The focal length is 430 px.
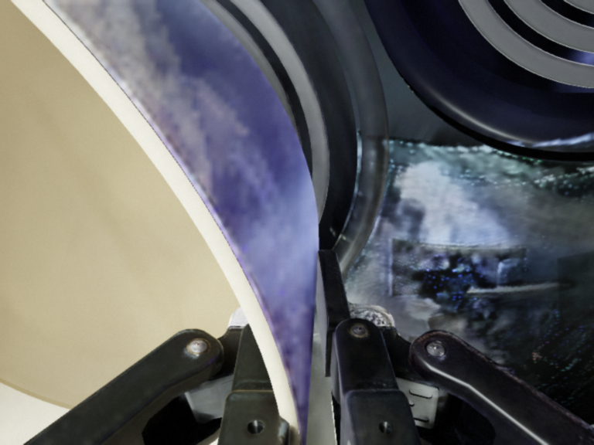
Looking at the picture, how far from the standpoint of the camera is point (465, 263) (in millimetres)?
215

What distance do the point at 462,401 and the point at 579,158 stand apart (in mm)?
170

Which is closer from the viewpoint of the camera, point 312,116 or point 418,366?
point 418,366

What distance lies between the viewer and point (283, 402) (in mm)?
77

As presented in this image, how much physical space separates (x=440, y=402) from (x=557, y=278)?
5.70 inches

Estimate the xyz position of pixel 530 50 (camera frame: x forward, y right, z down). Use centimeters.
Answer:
(15.3, 8.3, -6.1)

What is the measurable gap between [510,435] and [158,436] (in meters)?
0.079

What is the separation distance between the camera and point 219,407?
0.106 metres

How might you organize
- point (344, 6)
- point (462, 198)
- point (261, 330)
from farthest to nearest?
point (462, 198) → point (344, 6) → point (261, 330)

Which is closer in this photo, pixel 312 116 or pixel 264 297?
pixel 264 297

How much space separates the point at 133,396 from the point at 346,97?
0.148 m

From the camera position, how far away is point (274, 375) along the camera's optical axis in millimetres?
74

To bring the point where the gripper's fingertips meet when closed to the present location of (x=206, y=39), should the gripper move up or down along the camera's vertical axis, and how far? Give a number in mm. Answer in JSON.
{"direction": "up", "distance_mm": 64}

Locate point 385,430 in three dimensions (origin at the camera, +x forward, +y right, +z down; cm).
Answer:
(8.0, 1.7, 3.9)

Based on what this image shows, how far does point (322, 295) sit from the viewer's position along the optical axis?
0.428 feet

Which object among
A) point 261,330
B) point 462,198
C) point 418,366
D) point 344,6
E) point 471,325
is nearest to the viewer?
point 261,330

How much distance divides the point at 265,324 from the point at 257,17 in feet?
0.430

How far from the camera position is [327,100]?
0.203 m

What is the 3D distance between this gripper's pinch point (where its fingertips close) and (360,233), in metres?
0.069

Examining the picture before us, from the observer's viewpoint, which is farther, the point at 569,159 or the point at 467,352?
the point at 569,159

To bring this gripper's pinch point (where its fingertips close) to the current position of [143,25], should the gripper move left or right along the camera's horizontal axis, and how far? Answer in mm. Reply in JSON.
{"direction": "left", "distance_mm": 32}

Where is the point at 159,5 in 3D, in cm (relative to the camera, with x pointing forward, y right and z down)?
(9.3, -3.0, -4.7)

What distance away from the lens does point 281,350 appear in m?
0.073

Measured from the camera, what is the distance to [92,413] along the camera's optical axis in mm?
85

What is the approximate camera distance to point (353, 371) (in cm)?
9.4

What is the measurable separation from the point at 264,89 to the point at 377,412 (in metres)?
0.096

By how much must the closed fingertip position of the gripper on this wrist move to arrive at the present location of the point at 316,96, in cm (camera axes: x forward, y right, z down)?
(2.3, 0.3, -6.9)
